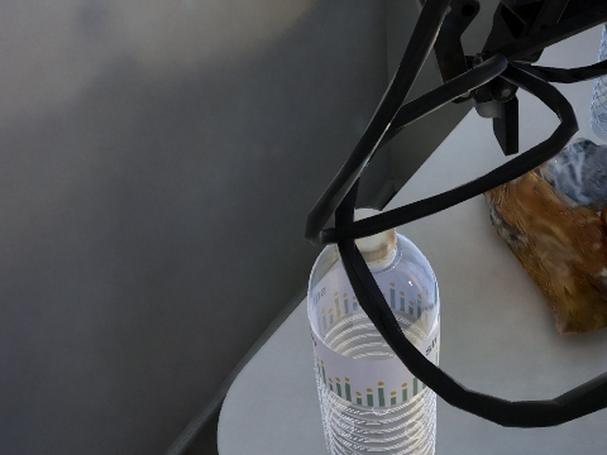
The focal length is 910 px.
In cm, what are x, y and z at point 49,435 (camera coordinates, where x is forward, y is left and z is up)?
(112.3, 31.2, -25.6)

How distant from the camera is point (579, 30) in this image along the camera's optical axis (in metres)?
0.267

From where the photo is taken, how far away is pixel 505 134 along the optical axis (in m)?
0.441

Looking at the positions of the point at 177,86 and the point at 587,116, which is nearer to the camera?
the point at 587,116

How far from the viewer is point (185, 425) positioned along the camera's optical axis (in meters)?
1.408

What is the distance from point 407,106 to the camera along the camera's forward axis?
25.5 cm

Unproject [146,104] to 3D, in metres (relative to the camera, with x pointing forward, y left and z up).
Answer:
(1.052, 0.182, 0.142)

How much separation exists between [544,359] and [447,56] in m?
0.256

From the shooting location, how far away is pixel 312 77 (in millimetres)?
1359

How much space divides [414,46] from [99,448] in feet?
3.747

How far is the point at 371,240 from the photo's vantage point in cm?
39.6

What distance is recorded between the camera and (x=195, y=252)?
1255 mm

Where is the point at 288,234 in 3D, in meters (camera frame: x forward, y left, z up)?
(1.475, 0.024, -0.011)

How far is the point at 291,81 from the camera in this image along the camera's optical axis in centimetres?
131.0

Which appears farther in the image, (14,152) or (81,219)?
(81,219)

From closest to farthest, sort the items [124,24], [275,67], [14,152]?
[14,152], [124,24], [275,67]

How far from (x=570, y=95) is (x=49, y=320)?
0.630 metres

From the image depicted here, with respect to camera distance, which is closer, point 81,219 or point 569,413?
point 569,413

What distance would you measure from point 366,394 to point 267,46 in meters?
0.849

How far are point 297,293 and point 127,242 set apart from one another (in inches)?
20.19

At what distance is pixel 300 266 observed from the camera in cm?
155.3

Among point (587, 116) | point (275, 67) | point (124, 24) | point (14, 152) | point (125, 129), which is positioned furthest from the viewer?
point (275, 67)

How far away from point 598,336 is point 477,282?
88 mm
